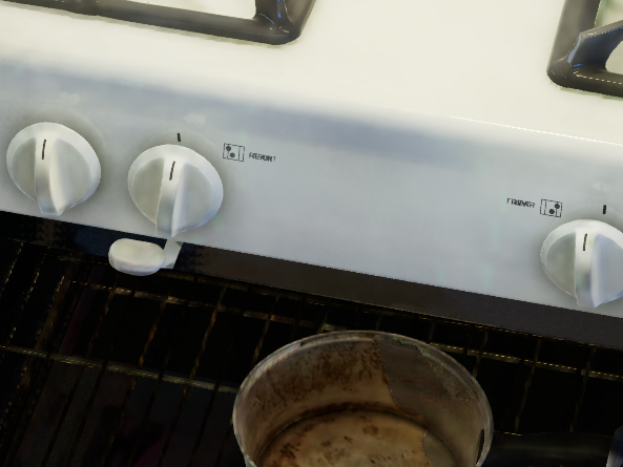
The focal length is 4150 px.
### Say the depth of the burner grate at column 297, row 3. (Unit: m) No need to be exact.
2.5 meters

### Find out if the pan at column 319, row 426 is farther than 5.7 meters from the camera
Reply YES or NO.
NO

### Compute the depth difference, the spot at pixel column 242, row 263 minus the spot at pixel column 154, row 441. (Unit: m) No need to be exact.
-0.5 meters

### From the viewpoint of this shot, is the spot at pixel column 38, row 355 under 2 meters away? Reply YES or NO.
NO

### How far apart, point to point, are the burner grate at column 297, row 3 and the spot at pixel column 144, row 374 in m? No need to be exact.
0.3 meters

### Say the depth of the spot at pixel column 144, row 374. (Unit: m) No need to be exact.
2.7 meters

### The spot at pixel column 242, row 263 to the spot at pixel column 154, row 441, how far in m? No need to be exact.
0.5 meters

